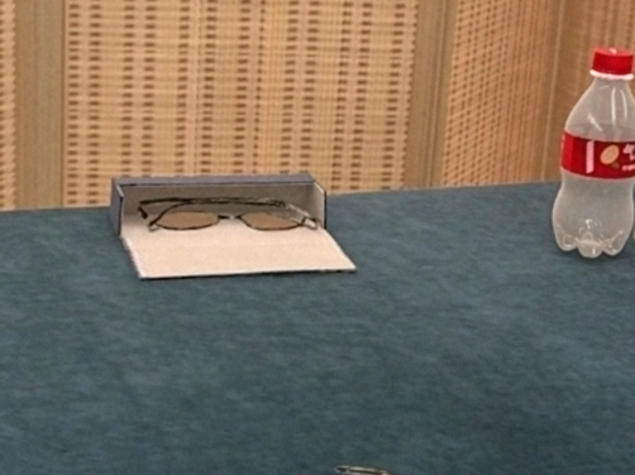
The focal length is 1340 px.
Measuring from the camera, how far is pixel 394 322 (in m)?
0.884

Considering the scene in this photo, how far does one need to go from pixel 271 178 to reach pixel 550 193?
0.906ft

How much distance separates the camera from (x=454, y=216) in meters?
1.113

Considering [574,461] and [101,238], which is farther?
[101,238]

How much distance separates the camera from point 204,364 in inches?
31.57

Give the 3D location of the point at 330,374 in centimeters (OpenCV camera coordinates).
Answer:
(0.8, 8.1, 80.1)

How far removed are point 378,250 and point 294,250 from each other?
0.225 ft

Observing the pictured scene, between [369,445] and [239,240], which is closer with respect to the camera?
[369,445]

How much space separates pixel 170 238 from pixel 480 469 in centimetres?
37.9

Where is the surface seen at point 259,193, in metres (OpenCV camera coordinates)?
(-0.046, -0.035, 1.075)

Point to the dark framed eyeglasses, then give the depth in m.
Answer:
[196, 224], 1.034 m

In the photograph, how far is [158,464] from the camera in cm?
68.3

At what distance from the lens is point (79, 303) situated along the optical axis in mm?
879

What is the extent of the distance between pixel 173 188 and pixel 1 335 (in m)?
0.265

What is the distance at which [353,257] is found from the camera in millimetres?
1001

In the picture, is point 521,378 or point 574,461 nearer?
point 574,461

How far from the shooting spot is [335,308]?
35.46 inches

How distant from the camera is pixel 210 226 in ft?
3.401

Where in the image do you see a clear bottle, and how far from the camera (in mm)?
(587, 221), 1012 mm
